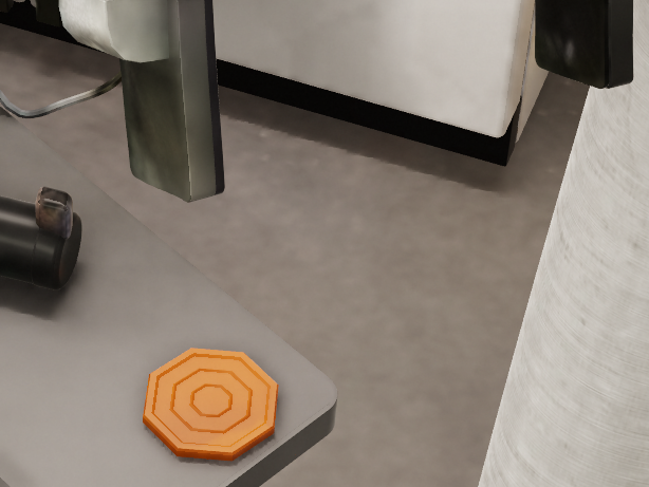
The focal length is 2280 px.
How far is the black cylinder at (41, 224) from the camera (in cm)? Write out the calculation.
Real span ≈ 5.1 cm
Opposite edges: (41, 186), (41, 287)
Apparent span = 287 - 186 = 101 px
Depth = focal length · real span / apparent span = 2280 · 5.1 / 101 = 115.1 cm
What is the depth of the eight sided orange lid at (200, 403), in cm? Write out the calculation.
Real span ≈ 6.3 cm
Opposite edges: (146, 399), (275, 409)
Apparent span = √((275 - 146)² + (409 - 399)²) = 129 px
Depth = focal length · real span / apparent span = 2280 · 6.3 / 129 = 111.3 cm
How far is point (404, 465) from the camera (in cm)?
213.7
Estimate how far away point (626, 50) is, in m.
0.433
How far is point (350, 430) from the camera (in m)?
2.161
